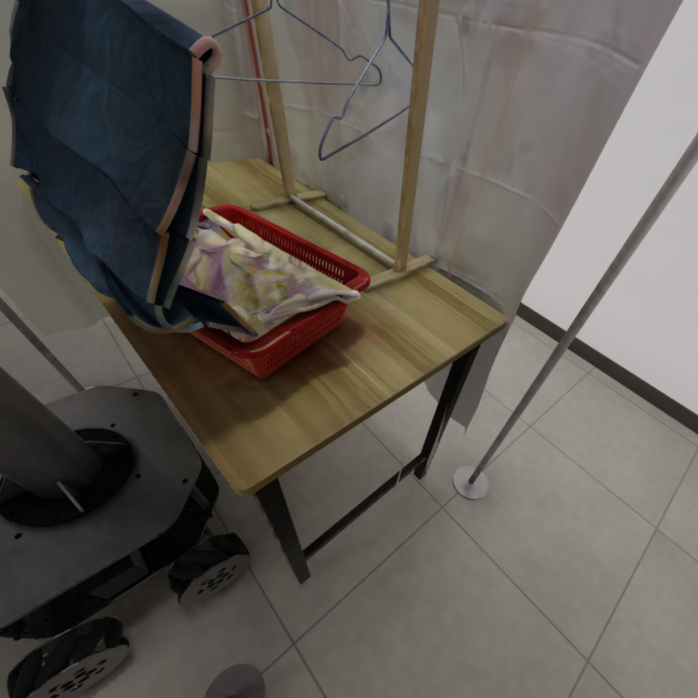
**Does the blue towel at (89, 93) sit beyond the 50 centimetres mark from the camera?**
No

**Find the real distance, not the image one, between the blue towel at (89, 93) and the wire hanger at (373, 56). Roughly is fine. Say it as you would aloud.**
Thirty-six centimetres

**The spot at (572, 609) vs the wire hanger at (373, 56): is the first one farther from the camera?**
Yes

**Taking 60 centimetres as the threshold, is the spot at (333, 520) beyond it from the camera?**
Yes

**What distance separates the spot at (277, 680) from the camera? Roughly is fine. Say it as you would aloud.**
Seventy-three centimetres

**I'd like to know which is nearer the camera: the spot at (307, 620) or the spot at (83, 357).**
The spot at (307, 620)

